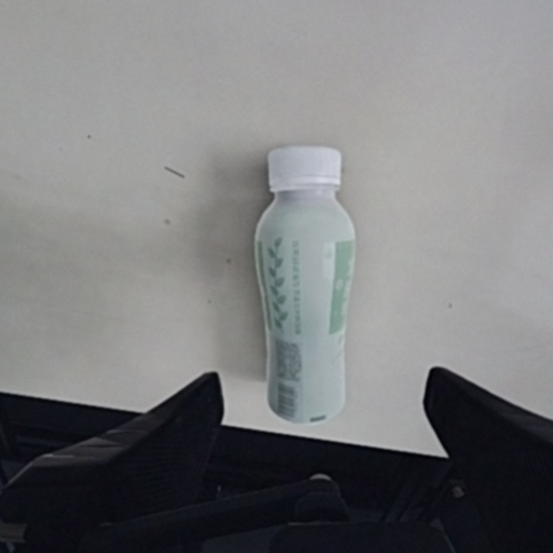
### Tell me whether the spot at pixel (x=484, y=408) is closer to the camera than the pale green bottle seen at (x=293, y=249). Write 1 for yes and 0 for no.
1

### Tell me whether the spot at pixel (x=257, y=513) is closer to the camera than the spot at pixel (x=350, y=139). Write 1 for yes and 0 for no.
1

### Tell me whether the spot at pixel (x=301, y=294) is closer to the camera than the spot at pixel (x=506, y=303). Write 1 for yes and 0 for no.
1

### Tell me whether the spot at pixel (x=25, y=294) is closer to the camera than the spot at pixel (x=401, y=94). Write 1 for yes and 0 for no.
0

